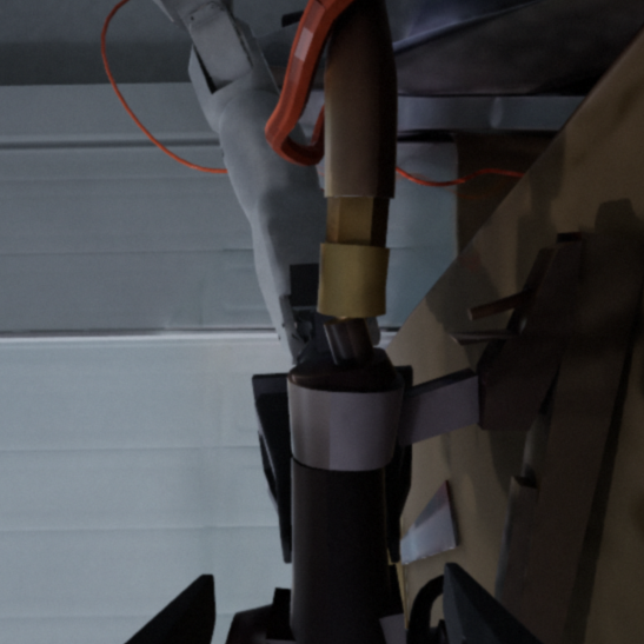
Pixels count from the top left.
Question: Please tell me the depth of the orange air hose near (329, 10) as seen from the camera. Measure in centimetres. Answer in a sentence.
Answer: The depth of the orange air hose near (329, 10) is 11.0 centimetres.

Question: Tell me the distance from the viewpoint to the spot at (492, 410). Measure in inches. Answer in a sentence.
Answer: The range from the camera to the spot at (492, 410) is 5.4 inches.

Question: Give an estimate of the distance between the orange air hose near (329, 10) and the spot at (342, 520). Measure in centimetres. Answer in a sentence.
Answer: distance from the orange air hose near (329, 10) to the spot at (342, 520) is roughly 17.2 centimetres

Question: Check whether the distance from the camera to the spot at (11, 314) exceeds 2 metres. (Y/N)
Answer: N

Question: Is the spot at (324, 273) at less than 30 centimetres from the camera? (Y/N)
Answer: Y

